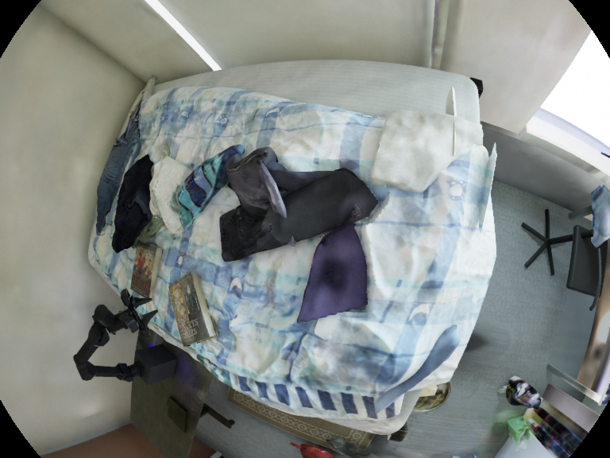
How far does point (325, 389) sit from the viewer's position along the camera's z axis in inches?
23.39

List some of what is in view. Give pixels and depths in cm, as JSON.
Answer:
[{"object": "book", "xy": [190, 310], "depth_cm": 74.9}, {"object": "dark purple cloth", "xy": [341, 246], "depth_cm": 63.1}, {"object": "black clothing", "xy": [132, 218], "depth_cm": 87.4}, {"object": "teal striped cloth", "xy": [214, 180], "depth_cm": 77.2}, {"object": "white cloth", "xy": [171, 182], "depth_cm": 87.9}, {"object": "dark grey jacket", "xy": [265, 176], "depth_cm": 60.2}]

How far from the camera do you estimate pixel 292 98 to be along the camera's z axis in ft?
2.85

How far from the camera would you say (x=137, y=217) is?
87.9 centimetres

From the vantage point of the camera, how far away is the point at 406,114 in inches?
23.45

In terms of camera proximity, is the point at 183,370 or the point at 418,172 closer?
the point at 418,172

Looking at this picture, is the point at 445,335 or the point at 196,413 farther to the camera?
the point at 196,413

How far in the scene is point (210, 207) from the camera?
34.63 inches

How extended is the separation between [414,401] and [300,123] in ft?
3.14

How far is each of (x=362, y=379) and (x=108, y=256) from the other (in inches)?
53.92

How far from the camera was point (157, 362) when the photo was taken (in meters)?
0.94

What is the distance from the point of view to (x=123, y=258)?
100.7 cm

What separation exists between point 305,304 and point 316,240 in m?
0.19

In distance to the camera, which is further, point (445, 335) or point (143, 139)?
point (143, 139)

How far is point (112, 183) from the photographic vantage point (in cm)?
108.5

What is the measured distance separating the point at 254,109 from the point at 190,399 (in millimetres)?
1484

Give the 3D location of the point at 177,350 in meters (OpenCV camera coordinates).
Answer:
(-0.696, 0.661, 1.071)

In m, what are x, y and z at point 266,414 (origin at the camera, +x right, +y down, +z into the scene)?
(-0.330, 1.589, 1.619)
